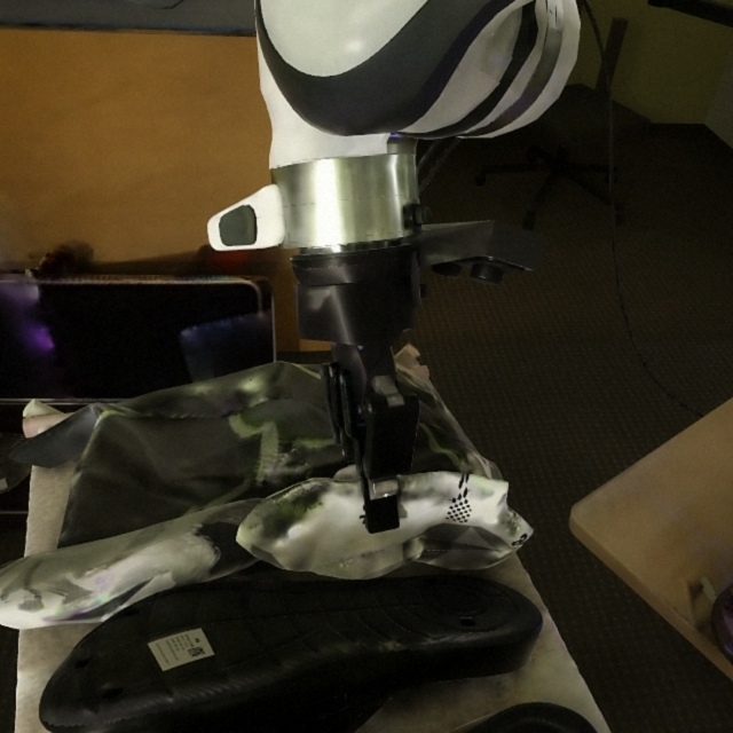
distance camera to pixel (546, 391) (meters): 2.22
pixel (521, 367) camera depth (meters): 2.30
pixel (63, 526) distance from viewpoint (meters): 0.51
foreground pick, pixel (727, 635) vs pixel (523, 485): pixel (727, 635)
measured depth of pixel (277, 212) (meters): 0.41
